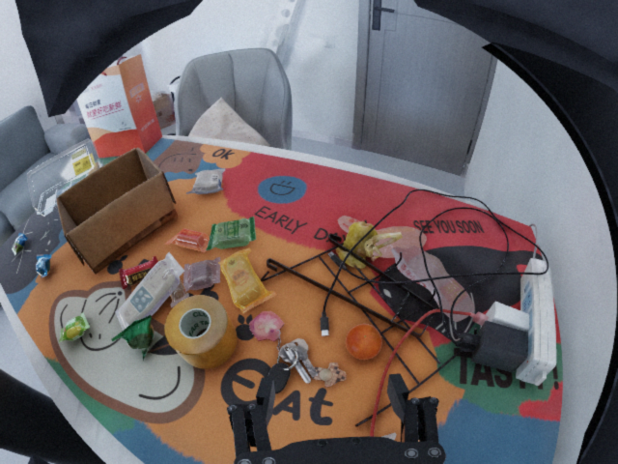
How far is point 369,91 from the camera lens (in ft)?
5.71

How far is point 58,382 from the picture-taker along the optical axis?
0.857 feet

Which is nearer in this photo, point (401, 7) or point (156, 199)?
point (156, 199)

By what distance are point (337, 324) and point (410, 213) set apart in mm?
248

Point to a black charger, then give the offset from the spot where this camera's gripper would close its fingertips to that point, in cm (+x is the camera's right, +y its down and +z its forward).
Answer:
[508,344], offset (20.8, 2.9, 9.2)

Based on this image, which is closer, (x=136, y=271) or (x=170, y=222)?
(x=136, y=271)

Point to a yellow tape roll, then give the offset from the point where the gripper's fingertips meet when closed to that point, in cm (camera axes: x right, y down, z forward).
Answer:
[213, 318], offset (-11.9, -0.1, 13.6)

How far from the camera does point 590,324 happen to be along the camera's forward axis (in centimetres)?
26.8

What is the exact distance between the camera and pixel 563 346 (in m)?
0.32

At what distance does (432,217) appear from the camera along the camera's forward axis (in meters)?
0.47

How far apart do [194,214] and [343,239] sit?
26.8cm

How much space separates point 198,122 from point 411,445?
1133 millimetres

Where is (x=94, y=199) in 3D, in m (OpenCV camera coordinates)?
(-0.426, -0.064, 0.463)

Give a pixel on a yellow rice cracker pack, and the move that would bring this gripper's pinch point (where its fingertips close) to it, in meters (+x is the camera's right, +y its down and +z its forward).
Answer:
(241,295), offset (-0.097, -0.018, 0.186)

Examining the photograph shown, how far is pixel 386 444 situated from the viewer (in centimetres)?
10.0

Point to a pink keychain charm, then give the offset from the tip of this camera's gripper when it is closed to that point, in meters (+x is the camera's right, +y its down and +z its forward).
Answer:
(266, 328), offset (-0.067, 0.020, 0.176)

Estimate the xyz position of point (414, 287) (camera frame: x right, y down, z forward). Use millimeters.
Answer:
(145, 76, 376)

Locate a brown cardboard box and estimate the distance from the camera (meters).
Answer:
[126,214], 0.396 meters

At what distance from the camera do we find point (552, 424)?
0.21 meters

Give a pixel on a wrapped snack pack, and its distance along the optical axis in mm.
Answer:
(172,271), 352 mm

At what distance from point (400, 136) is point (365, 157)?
29.1 cm

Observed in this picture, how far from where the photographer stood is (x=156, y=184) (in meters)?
0.42

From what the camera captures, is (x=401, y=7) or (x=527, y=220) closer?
(x=527, y=220)
